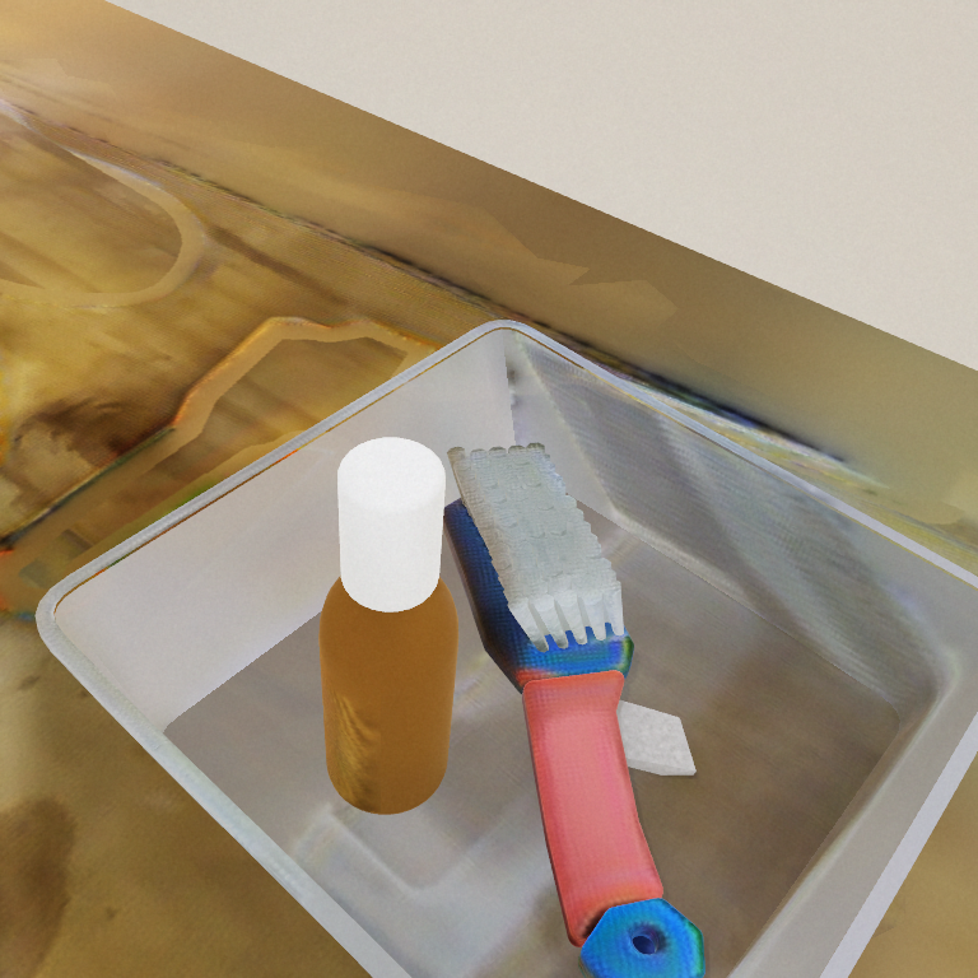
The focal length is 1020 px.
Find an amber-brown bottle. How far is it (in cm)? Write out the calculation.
Position in the image: (366, 692)
Endpoints: (322, 693), (453, 697)
Apparent span = √((453 − 322)² + (697 − 693)²) = 131 px
Real span ≈ 3.0 cm
Distance from the camera = focal length × real span ÷ apparent span = 1020 × 3.0 ÷ 131 = 23.4 cm
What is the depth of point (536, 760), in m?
0.26
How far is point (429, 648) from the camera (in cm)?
21.9
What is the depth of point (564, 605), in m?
0.28
